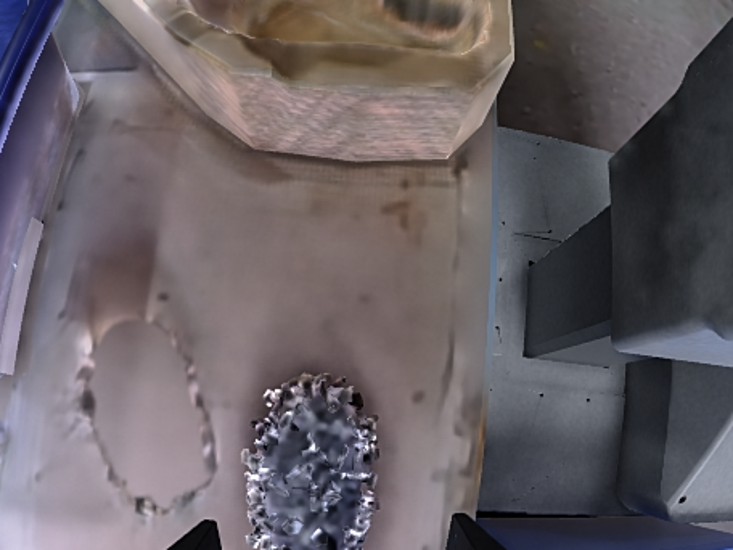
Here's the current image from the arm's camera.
What's the distance from my viewpoint to the spot at pixel <240, 66>, in centimeters? No need to be exact. Format: JSON
Answer: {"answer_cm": 12}
What's the camera depth reading for the spot at pixel <672, 309>, in centimeters? No need to be exact. Format: JSON
Answer: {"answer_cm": 28}
What's the depth to the spot at pixel <410, 89>, in centimeters? No need to be exact. Format: JSON
Answer: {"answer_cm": 13}
Now find how far the spot at pixel <410, 89> is from the spot at pixel <240, 66>. I need it in centimeters. No need to be exact. Format: JSON
Answer: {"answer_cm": 4}
How far does the spot at pixel <269, 123> sit from the spot at pixel <672, 309>, in centimeters? No need to be exact. Format: JSON
Answer: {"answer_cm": 26}
